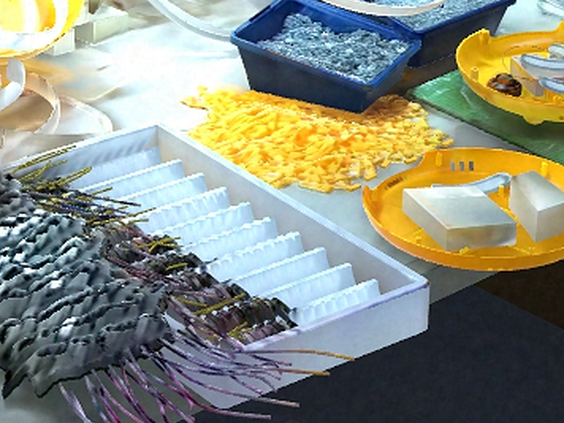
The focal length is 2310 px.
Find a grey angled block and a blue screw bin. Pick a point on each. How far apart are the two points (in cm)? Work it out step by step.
Grey angled block: at (555, 217), depth ≈ 180.9 cm
Blue screw bin: at (263, 27), depth ≈ 205.4 cm
Offset in the image plane ≈ 30.1 cm
Depth offset = 205.4 − 180.9 = 24.5 cm
Straight-line distance = √(offset in the image plane² + depth offset²) = √(30.1² + 24.5²) = 38.8 cm
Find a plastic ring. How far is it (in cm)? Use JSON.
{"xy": [369, 10], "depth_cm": 188.3}
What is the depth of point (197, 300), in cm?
164.1
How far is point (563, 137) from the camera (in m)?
1.976
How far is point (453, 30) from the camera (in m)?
2.111
